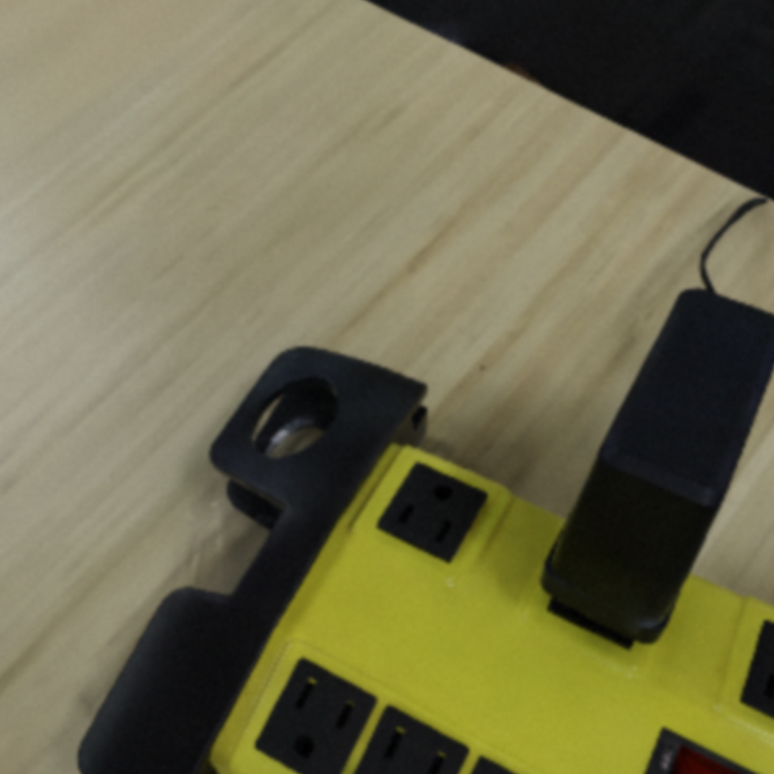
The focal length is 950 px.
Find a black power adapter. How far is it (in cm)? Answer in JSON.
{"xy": [658, 538], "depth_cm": 22.8}
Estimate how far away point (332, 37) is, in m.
0.469
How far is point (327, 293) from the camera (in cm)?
39.2
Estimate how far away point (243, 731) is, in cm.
27.0
